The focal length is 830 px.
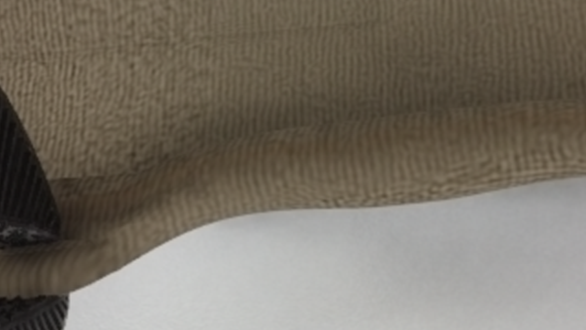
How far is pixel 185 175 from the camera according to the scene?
0.20m

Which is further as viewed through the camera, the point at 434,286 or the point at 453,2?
the point at 434,286

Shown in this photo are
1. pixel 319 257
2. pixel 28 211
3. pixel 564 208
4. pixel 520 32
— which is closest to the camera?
pixel 28 211

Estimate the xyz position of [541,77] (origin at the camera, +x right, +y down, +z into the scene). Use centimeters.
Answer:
(6.5, -2.3, 21.5)

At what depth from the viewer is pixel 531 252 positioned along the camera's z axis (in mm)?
301

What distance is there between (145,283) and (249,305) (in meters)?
0.04

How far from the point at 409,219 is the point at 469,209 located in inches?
0.85

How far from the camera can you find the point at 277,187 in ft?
0.63

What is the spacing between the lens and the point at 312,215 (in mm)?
303

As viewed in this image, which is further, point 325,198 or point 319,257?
point 319,257

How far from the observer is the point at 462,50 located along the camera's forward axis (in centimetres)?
22.0

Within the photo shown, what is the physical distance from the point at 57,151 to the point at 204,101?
0.140ft

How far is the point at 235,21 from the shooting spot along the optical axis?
23.5 cm

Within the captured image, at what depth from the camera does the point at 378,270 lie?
0.31 meters

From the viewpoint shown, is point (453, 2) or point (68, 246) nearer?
point (68, 246)

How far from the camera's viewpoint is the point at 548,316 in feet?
1.03

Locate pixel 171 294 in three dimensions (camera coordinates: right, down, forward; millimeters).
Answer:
(-47, 50, 327)

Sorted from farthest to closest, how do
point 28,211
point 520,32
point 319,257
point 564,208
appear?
point 319,257, point 564,208, point 520,32, point 28,211

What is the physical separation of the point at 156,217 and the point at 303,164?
0.04 m

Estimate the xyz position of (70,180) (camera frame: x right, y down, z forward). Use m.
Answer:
(-0.054, 0.004, 0.205)

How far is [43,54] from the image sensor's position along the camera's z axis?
244 millimetres

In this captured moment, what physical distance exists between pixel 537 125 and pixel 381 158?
0.04 meters

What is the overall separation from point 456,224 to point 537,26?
10.0 centimetres
